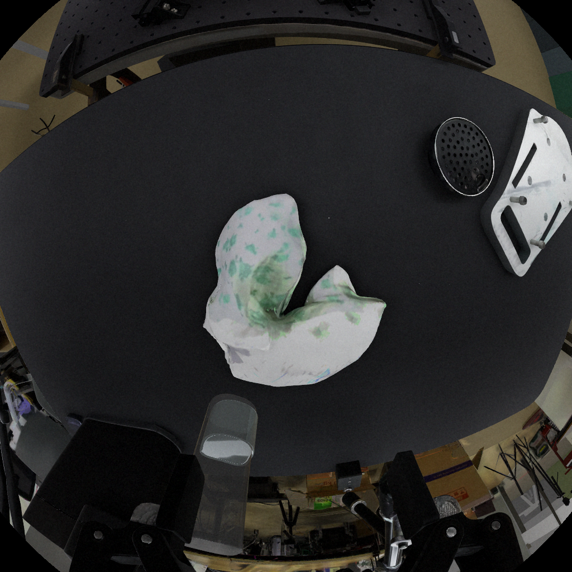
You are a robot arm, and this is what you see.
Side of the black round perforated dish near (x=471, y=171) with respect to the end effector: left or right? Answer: right
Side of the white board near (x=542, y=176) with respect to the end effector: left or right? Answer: right
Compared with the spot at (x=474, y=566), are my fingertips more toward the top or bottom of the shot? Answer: top
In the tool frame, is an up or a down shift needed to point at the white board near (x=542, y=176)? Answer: up
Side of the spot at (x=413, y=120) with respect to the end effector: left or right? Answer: right
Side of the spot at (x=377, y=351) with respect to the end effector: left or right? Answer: right
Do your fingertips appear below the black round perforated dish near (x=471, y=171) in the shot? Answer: yes
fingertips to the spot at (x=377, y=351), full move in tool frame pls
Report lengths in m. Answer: right: 0.116; down: 0.073; forward: 0.196
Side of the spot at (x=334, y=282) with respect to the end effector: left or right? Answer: right
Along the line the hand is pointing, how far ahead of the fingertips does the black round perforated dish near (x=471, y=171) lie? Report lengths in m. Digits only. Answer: 0.157
